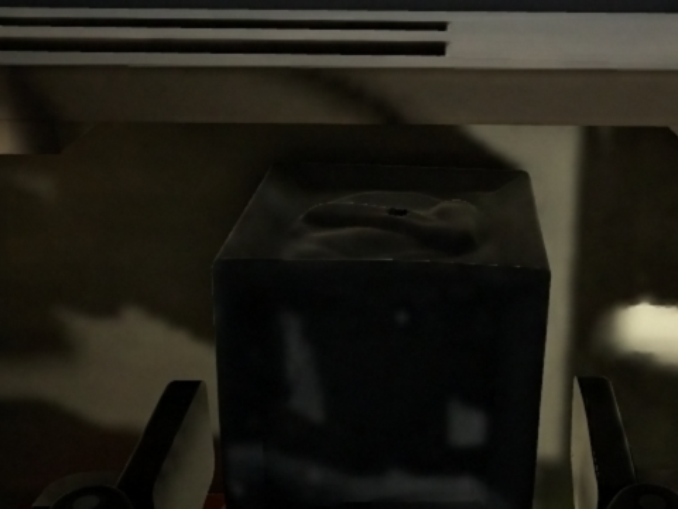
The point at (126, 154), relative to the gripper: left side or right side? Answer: left
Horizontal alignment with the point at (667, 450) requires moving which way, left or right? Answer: right
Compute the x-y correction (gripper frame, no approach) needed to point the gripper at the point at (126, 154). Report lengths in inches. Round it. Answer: left by 2 / up by 2
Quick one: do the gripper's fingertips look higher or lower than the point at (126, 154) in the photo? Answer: Lower.
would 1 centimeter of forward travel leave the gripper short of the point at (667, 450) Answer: Yes.
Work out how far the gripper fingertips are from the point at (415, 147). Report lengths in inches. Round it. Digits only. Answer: 2
